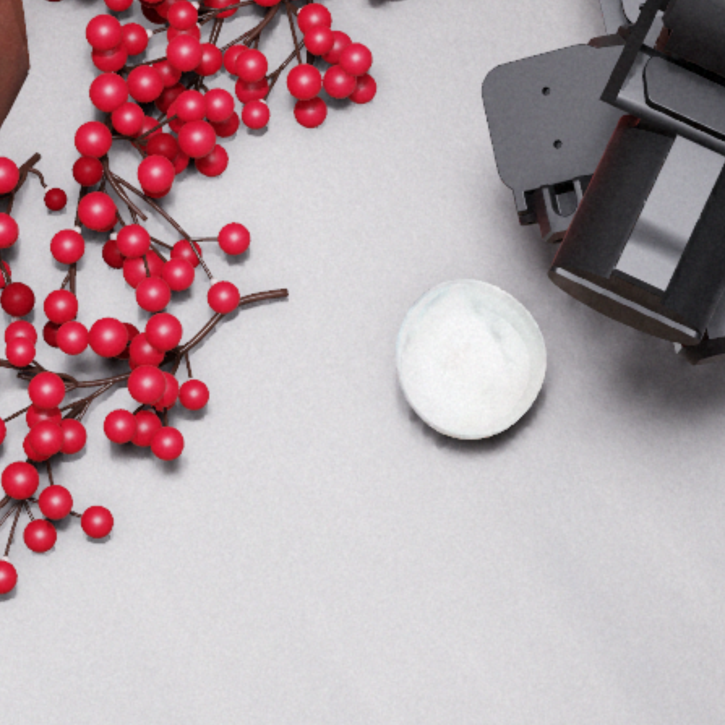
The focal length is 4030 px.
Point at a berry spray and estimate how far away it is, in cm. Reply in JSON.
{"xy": [159, 281], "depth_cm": 158.3}
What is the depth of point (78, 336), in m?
1.552
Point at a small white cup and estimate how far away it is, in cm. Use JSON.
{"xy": [443, 341], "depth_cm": 158.9}
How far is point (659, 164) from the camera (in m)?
1.361
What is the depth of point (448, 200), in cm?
162.0
